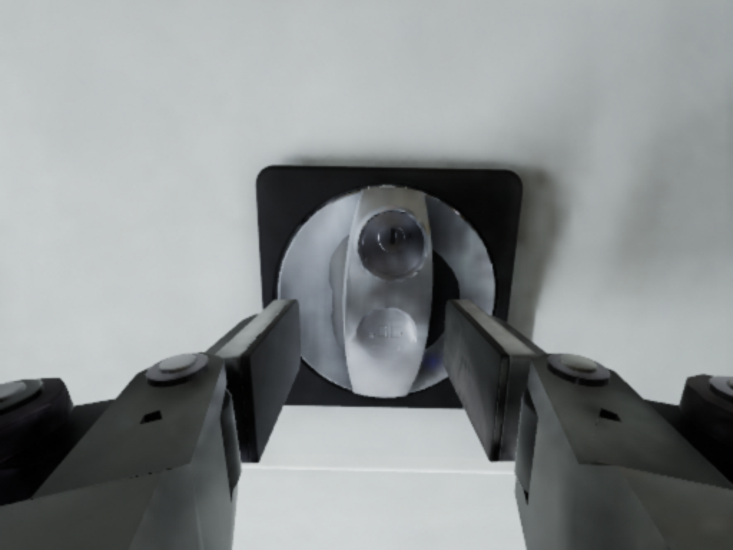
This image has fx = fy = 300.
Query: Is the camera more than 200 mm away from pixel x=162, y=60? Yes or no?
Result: No.
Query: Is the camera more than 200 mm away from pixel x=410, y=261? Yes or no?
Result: No.
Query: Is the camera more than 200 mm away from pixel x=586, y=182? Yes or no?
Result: No.
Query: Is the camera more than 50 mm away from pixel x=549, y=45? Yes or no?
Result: Yes.
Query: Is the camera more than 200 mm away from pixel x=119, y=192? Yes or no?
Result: No.
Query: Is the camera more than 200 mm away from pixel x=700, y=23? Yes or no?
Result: No.
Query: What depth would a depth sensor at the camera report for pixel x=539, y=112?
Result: 95 mm.
